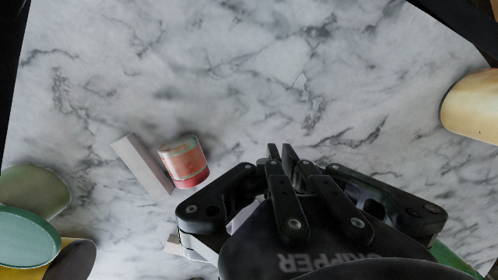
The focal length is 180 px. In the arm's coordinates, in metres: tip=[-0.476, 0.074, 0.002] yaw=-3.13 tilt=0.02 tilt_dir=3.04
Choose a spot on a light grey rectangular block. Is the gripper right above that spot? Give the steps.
Light grey rectangular block: pixel (149, 173)
Where the gripper would land: (267, 130)
Offset right in the image ≈ -0.152 m
Offset up in the image ≈ -0.054 m
Image right, in the arm's axes = (cos(yaw), sin(yaw)) = (cos(-3.13), sin(-3.13)) = (-1.000, -0.012)
Image up, in the arm's axes = (-sin(yaw), cos(yaw)) = (0.012, -1.000)
Move = offset right × image right + offset up × image up = -0.152 × (-1.000, -0.012) + (-0.054) × (0.012, -1.000) = (0.151, 0.056) m
Goal = tip + move = (-0.476, 0.074) + (0.151, 0.056) = (-0.325, 0.130) m
Length of the move = √(0.151² + 0.056²) = 0.161 m
Lined up (within 0.02 m)? 0.161 ≥ 0.02, so no
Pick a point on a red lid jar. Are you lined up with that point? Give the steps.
Red lid jar: pixel (184, 162)
Where the gripper would land: (267, 130)
Offset right in the image ≈ -0.096 m
Offset up in the image ≈ -0.024 m
Image right, in the arm's axes = (cos(yaw), sin(yaw)) = (cos(-3.13), sin(-3.13)) = (-1.000, -0.012)
Image up, in the arm's axes = (-sin(yaw), cos(yaw)) = (0.012, -1.000)
Move = offset right × image right + offset up × image up = -0.096 × (-1.000, -0.012) + (-0.024) × (0.012, -1.000) = (0.096, 0.025) m
Goal = tip + move = (-0.476, 0.074) + (0.096, 0.025) = (-0.380, 0.099) m
Length of the move = √(0.096² + 0.025²) = 0.099 m
Lined up (within 0.02 m)? 0.099 ≥ 0.02, so no
